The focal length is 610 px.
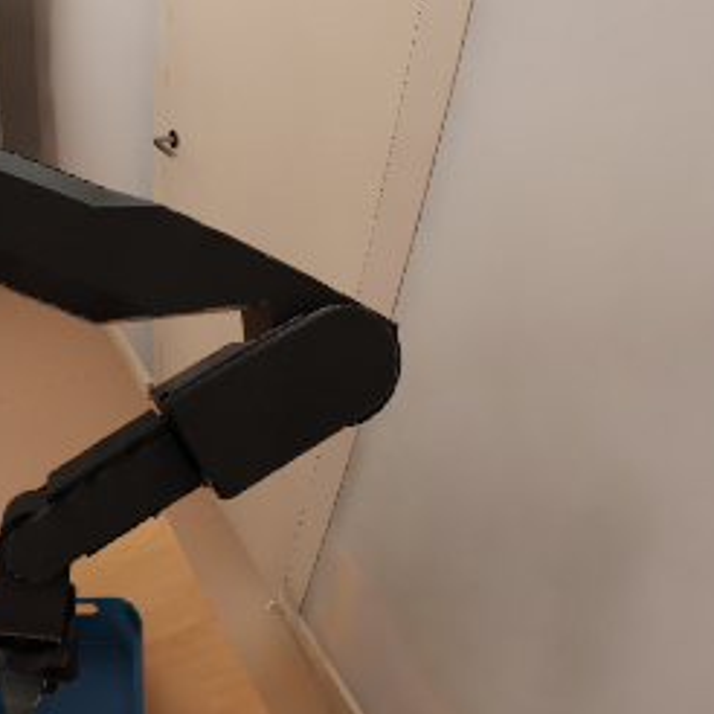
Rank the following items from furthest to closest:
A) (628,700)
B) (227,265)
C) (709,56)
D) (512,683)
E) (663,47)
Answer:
(512,683)
(628,700)
(663,47)
(709,56)
(227,265)

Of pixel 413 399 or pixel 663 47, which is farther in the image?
pixel 413 399

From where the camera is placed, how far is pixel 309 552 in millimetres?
1337

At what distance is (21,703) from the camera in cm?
38.5

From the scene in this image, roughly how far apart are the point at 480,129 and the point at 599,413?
36.1 cm

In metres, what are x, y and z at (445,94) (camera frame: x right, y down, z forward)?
(0.121, -0.339, 0.741)

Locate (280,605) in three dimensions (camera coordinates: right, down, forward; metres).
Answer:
(-0.197, 0.659, 1.524)

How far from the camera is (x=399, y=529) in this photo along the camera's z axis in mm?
1035

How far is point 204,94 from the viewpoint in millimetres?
1250

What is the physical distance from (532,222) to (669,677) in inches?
21.93

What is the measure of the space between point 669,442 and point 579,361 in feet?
0.455

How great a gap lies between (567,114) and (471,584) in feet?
2.224

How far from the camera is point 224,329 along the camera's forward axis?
1447 millimetres

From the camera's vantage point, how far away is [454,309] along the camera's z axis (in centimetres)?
82.9

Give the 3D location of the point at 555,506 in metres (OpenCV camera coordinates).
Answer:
(0.258, 0.178, 0.739)

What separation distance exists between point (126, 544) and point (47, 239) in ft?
1.812

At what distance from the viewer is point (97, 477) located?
37.9cm

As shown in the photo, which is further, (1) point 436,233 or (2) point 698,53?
(1) point 436,233

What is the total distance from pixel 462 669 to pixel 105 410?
61.03 inches

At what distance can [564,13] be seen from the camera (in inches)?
22.71

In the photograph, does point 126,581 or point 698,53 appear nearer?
point 698,53

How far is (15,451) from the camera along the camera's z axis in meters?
1.772

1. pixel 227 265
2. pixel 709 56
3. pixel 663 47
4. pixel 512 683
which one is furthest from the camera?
pixel 512 683
